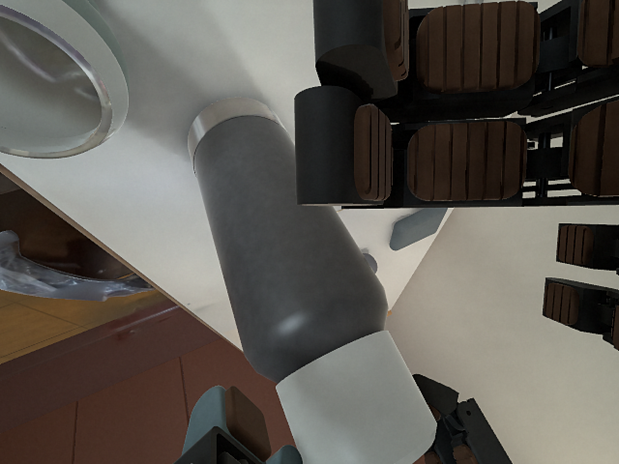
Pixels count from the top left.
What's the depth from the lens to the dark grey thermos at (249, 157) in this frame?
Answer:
Approx. 18.4 centimeters
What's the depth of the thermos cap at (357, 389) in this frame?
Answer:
Approx. 11.6 centimeters
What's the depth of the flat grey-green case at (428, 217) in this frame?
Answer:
Approx. 52.9 centimeters
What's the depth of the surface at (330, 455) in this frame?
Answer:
Approx. 10.9 centimeters
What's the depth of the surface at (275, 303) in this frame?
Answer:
Approx. 13.0 centimeters
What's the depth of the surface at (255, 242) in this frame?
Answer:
Approx. 14.9 centimeters
